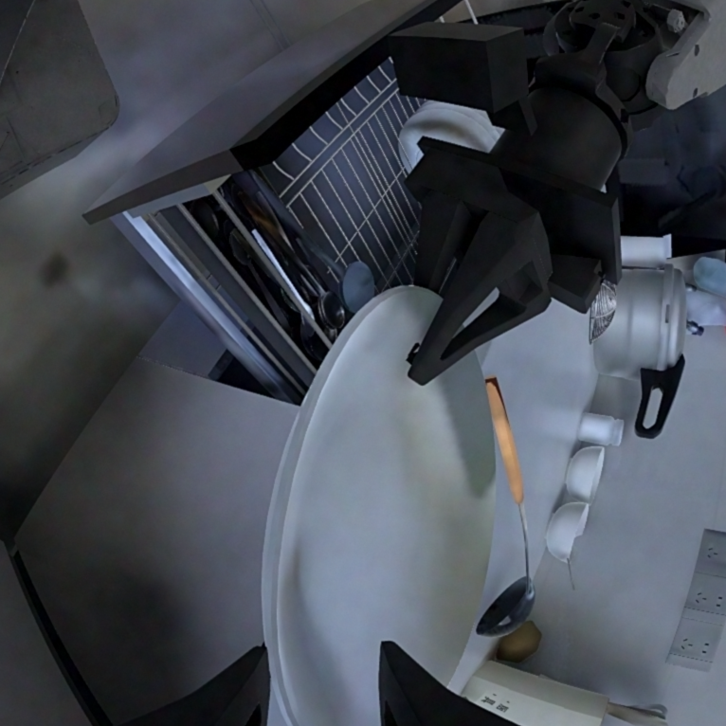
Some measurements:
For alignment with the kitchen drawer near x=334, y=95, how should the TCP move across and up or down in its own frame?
right: 1 millimeter, up: 249 millimeters
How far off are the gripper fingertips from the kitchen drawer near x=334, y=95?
325 millimeters
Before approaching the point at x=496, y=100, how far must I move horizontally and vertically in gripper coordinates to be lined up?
right: 52 millimeters / up: 150 millimeters
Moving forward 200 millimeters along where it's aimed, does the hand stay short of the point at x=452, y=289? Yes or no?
no
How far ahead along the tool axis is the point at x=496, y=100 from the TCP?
36 millimeters
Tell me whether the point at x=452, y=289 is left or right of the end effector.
right
